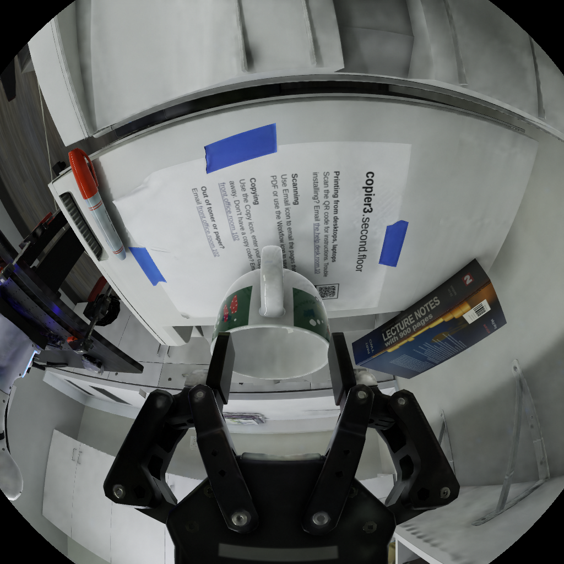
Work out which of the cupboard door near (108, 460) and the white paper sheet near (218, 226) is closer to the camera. The white paper sheet
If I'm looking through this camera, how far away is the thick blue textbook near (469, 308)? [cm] 25.8 cm
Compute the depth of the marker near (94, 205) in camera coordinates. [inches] 6.9 in
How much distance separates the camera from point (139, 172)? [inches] 6.9 in
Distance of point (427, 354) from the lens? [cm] 35.2 cm
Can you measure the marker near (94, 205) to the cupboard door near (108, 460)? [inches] 75.9 in
